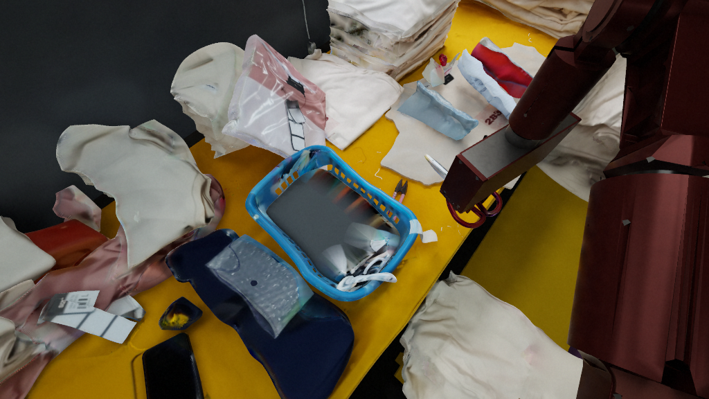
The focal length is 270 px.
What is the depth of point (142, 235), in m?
0.50
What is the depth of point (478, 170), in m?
0.30
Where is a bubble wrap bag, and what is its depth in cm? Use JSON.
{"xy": [277, 291], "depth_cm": 44.5}
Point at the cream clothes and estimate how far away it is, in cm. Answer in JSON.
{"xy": [163, 178], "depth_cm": 51.9}
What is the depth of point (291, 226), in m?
0.52
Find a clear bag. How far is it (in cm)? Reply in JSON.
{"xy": [275, 116], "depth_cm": 55.9}
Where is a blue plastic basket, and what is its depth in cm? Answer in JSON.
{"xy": [325, 156], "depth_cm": 56.9}
